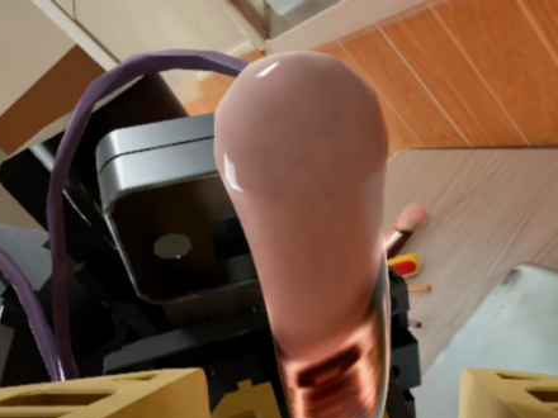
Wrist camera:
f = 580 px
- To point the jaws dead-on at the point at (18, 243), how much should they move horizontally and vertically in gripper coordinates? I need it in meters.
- 0.157 meters to the left, 0.032 meters down
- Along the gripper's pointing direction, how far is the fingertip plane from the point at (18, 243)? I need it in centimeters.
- 18.1 centimeters
